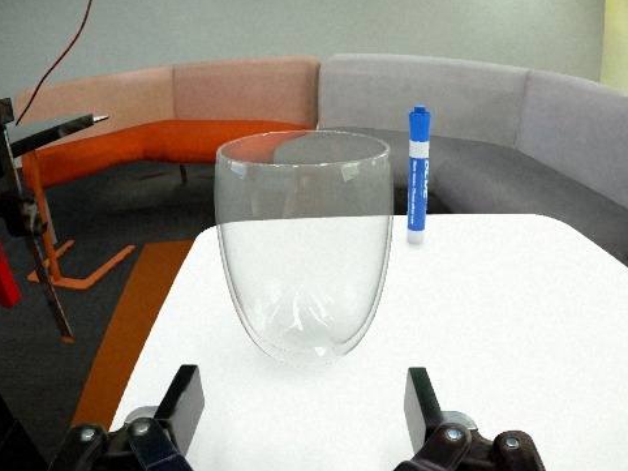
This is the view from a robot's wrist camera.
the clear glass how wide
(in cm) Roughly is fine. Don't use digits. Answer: eight centimetres
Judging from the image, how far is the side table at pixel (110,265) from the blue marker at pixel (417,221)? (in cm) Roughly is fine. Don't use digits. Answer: one hundred sixty-four centimetres
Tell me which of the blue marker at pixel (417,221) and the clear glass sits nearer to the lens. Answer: the clear glass
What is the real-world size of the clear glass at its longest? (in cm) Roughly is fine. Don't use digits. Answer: thirteen centimetres
